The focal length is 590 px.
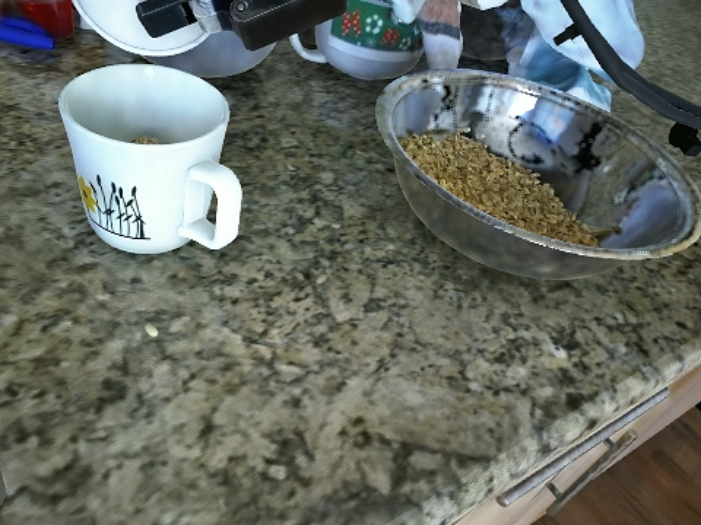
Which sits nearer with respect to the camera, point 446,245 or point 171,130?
point 171,130

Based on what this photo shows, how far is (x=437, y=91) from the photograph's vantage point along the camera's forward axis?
0.51m

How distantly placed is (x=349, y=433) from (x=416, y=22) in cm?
39.3

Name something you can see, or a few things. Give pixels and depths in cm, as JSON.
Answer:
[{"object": "steel bowl", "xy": [672, 216], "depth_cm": 43.6}]

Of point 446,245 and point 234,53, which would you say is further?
point 234,53

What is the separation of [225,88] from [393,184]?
0.19 m

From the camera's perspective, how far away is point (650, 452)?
1479mm

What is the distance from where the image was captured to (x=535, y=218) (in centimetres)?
48.6

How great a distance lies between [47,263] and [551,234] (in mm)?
366

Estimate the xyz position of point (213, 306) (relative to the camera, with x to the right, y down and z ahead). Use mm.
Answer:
(-83, 27, 353)

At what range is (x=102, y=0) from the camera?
298 mm

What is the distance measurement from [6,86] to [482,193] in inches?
16.00

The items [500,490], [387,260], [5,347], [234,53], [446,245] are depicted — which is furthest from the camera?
[234,53]

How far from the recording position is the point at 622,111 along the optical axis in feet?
2.34

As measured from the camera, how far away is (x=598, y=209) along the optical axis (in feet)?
1.66

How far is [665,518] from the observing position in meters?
1.35

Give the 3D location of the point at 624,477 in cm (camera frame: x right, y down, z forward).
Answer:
(62.5, 49.4, 140.7)

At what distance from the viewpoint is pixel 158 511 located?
259 mm
